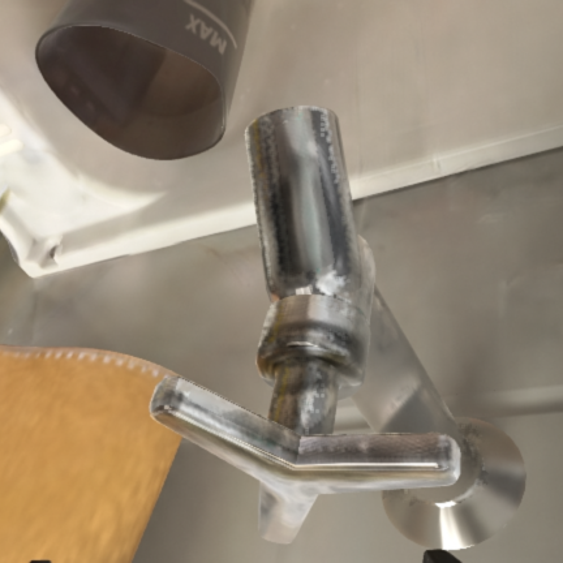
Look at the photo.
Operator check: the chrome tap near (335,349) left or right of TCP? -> right
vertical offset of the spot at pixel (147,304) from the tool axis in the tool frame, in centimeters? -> 6.8cm down
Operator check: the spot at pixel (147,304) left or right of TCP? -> left
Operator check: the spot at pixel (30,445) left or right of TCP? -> left
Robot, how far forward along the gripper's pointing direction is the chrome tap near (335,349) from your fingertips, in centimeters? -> approximately 5.0cm
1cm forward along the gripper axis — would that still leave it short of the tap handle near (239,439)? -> yep
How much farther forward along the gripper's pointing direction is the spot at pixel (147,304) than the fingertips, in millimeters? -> approximately 263mm
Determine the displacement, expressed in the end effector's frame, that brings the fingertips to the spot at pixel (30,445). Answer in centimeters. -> 5.7cm left, 4.0cm down, 9.7cm forward
